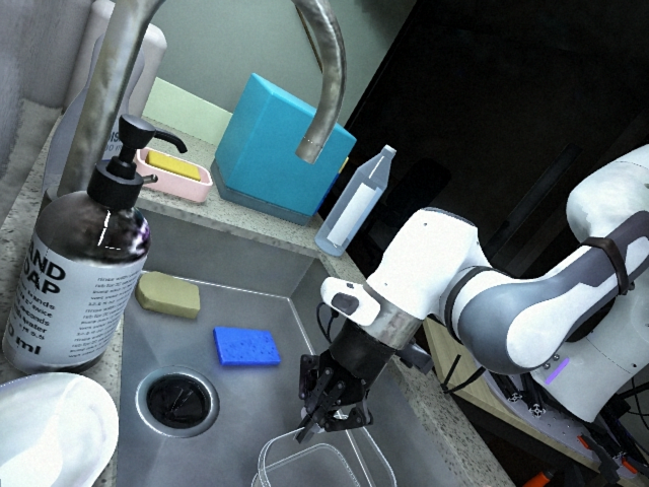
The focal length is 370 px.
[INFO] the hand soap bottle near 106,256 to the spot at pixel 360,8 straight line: 40.1 inches
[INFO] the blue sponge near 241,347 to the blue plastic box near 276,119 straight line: 16.8 inches
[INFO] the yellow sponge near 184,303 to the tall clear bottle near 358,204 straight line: 15.2 inches
